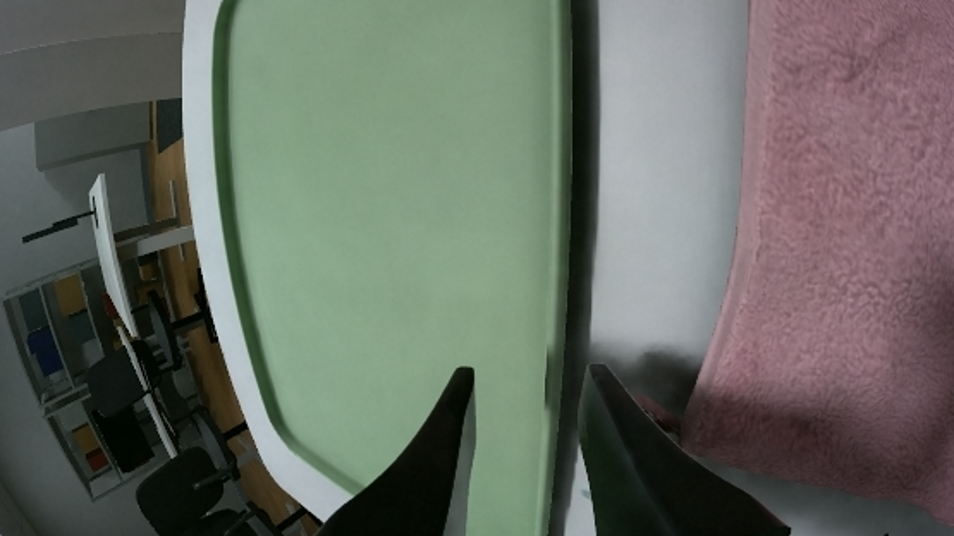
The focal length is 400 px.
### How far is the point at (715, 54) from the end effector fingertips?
Approximately 11.4 cm.

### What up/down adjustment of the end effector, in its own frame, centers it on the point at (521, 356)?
Down by 1.4 cm.

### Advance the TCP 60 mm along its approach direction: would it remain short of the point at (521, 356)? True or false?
False

